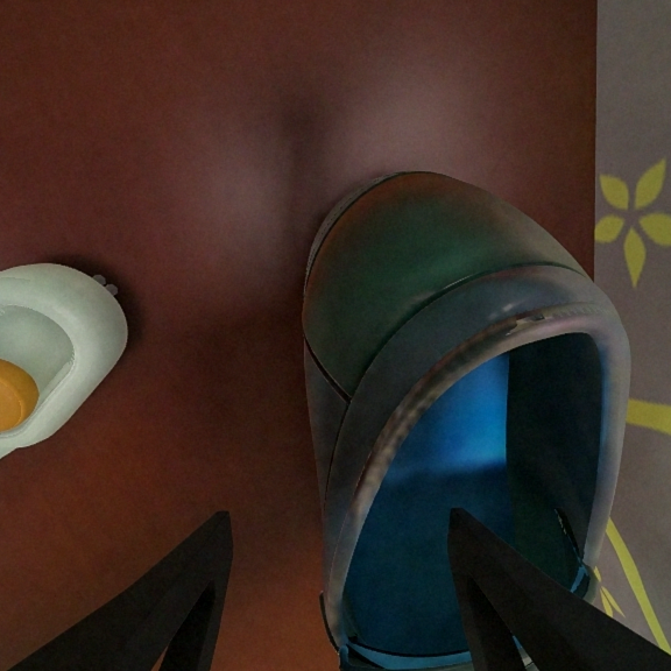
Operator: Please state the horizontal and vertical adjustment that aligns the gripper's axis with the point at (63, 580). Answer in a sentence.
Robot: The gripper is lined up with the point at (63, 580) once it moves 14.4 cm left and 10.6 cm down.
Operator: Tell me the up/down offset of the point at (219, 181) relative to the end effector's line of sight in the wrist image. Answer in a sentence.
Robot: Relative to where the jaws point in the wrist view, the point at (219, 181) is 8.8 cm up.
Operator: which direction should the robot hand go, and how much, to face the point at (50, 240) straight on
Answer in a sentence.
Robot: The gripper is lined up with the point at (50, 240) once it moves 10.6 cm left and 6.8 cm up.
Operator: The point at (219, 181) is on the left or the right of the end effector? Answer in a sentence.
Robot: To bring the tool in line with the point at (219, 181), nudge it left.
Operator: Give me the depth of the point at (63, 580). Tell me briefly.
Robot: The point at (63, 580) is at a depth of 20.0 cm.
Operator: Is the point at (219, 181) still farther away than 20 cm along the line the tool tip is pointing?
Robot: no
